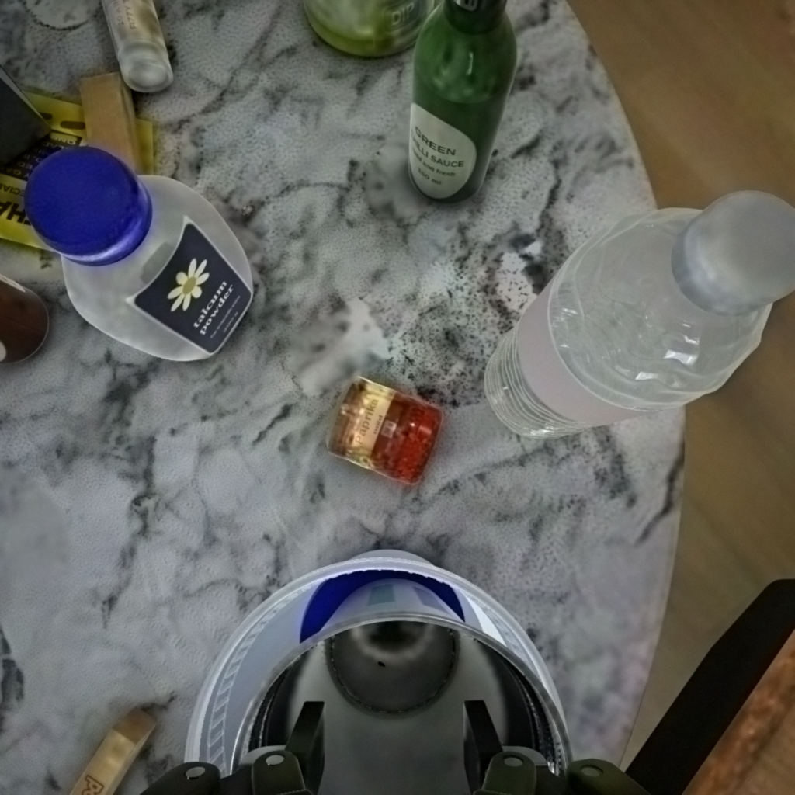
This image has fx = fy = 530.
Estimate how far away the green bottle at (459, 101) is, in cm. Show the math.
True size ≈ 4.6 cm
Opposite edges: (411, 99), (506, 103)
Size in the image = √((506 − 411)² + (103 − 99)²) = 95 px
Depth = focal length × true size ÷ size in the image = 530 × 4.6 ÷ 95 = 25.7 cm
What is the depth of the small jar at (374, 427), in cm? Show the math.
True size ≈ 4.3 cm
Opposite edges: (334, 411), (413, 442)
Size in the image = √((413 − 334)² + (442 − 411)²) = 85 px
Depth = focal length × true size ÷ size in the image = 530 × 4.3 ÷ 85 = 26.8 cm
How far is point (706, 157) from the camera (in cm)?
114.7
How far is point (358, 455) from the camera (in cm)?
27.3
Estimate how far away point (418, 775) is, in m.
0.220
